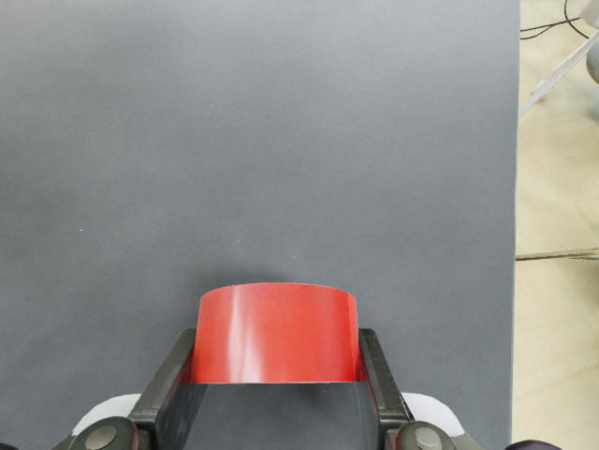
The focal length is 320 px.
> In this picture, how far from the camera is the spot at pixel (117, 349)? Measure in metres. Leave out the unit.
0.137
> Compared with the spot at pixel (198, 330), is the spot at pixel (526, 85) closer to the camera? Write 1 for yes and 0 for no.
0
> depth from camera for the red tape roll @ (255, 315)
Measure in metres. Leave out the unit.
0.082
